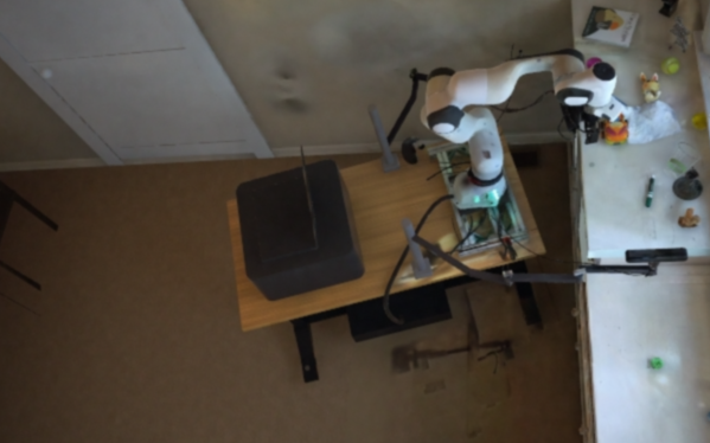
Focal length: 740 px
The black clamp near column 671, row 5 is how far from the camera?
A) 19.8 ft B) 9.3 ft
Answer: B
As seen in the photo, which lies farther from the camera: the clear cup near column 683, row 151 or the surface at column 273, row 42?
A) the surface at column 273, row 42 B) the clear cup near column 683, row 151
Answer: A
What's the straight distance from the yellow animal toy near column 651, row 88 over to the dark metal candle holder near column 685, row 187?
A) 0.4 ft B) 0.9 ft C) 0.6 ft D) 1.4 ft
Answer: D
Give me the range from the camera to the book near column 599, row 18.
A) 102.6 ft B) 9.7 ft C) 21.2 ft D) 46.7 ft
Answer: B
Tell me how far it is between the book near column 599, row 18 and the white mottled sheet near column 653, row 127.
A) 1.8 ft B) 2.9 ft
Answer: A
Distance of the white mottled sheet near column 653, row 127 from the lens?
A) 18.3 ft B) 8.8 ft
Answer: B
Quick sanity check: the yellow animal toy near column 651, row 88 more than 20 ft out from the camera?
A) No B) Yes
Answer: A
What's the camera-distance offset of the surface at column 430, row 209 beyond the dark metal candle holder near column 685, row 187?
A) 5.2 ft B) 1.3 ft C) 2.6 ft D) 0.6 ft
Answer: B
